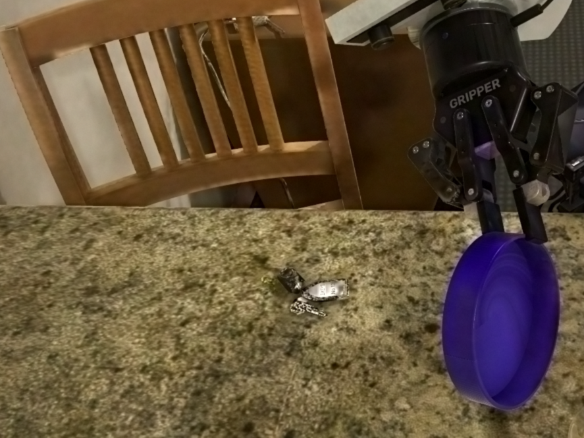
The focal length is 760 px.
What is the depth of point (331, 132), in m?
1.237
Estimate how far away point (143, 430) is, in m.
0.631
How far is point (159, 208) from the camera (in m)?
0.855
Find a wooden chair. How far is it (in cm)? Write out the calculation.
Location: (25, 72)
Endpoints: (37, 142), (335, 79)
Span in the image = √((335 − 37)² + (142 − 79)²) = 305 px
True span ≈ 46.9 cm
Distance = focal length × true span / span in the image = 760 × 46.9 / 305 = 116.9 cm
